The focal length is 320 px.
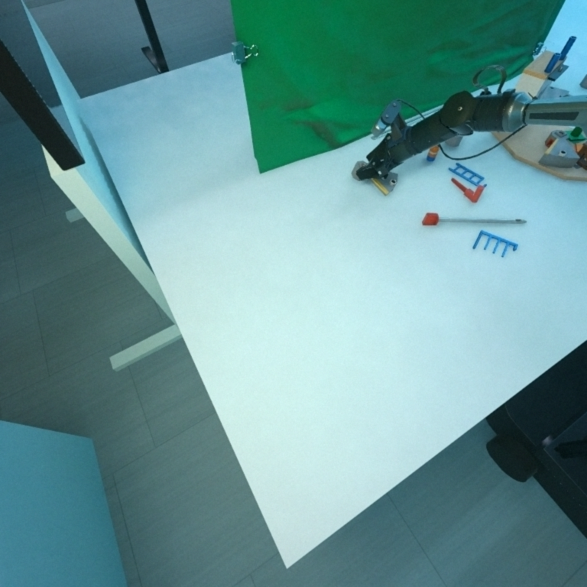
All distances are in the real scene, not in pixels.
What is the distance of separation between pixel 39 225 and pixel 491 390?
2.24 m

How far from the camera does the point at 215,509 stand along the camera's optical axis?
1.08 m

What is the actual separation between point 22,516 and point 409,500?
1100 millimetres

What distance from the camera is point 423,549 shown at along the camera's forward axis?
3.306 feet

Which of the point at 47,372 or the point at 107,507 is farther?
the point at 47,372

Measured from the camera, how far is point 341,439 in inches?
19.64

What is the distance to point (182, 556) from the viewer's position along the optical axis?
40.17 inches

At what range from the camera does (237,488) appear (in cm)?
111.1

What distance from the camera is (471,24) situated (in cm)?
82.4

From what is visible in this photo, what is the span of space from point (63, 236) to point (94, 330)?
0.67 metres

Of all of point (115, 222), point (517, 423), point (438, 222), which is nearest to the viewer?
point (115, 222)

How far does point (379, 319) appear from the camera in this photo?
60.1 centimetres

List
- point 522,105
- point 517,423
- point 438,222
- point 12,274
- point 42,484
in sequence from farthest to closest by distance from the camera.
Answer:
point 12,274 → point 517,423 → point 42,484 → point 438,222 → point 522,105

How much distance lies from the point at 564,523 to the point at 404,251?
1104mm

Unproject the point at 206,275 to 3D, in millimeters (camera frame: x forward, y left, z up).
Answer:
(668, 182, 38)

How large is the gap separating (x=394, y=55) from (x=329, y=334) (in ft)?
2.30

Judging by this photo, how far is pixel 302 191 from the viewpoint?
78.6cm

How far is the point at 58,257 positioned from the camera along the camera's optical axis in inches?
65.65

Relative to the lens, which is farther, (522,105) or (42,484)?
(42,484)

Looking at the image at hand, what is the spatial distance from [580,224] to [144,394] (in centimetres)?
147.7

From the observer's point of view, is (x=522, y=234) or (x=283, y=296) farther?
(x=522, y=234)

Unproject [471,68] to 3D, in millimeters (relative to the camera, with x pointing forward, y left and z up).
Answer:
(923, -516, 653)

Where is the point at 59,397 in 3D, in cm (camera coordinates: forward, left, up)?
(129.4, 94.9, -42.4)
